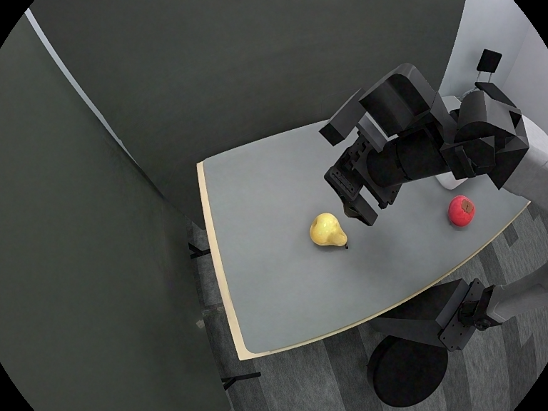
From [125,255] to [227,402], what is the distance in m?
0.838

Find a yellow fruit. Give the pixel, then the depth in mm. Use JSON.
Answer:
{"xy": [332, 235], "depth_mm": 456}

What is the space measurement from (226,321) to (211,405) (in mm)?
562

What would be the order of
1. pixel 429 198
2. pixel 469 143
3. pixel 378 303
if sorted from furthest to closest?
1. pixel 429 198
2. pixel 378 303
3. pixel 469 143

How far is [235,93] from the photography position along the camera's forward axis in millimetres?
682

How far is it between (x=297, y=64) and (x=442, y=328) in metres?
0.904

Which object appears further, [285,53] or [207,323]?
[207,323]

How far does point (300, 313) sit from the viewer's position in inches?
17.36

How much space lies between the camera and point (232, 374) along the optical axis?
99.4 centimetres

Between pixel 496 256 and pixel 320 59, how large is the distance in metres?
1.820

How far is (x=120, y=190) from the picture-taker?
0.675m

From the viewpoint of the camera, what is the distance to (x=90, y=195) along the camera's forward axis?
50.2 centimetres

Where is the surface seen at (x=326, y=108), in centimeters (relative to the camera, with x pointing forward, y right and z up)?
(85.7, 22.6, 42.1)

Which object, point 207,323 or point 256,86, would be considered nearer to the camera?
point 256,86

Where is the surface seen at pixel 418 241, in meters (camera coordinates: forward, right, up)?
(0.468, 0.370, -0.092)

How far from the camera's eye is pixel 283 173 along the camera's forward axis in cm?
61.5

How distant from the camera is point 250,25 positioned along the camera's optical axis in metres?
0.480

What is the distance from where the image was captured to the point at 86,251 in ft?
1.395

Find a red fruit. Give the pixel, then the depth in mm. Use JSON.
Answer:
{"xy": [465, 211], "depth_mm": 413}
